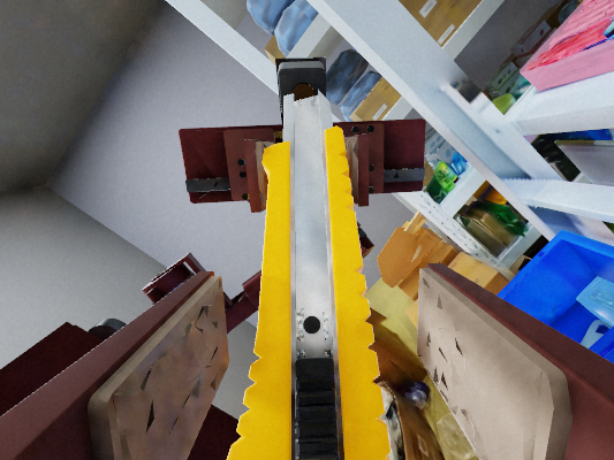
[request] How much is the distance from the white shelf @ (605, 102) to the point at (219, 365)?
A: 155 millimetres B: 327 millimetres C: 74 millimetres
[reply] B
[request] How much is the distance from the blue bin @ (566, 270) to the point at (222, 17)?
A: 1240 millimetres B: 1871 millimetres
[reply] A
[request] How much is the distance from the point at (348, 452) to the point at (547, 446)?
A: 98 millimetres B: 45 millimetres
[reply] B
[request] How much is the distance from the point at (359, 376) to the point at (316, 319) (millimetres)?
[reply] 17 millimetres
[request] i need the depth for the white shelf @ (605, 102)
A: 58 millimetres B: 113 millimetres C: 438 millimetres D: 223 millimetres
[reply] D
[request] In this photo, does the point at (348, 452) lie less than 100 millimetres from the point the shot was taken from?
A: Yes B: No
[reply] A
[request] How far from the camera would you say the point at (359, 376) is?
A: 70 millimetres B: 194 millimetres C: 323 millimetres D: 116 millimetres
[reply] A
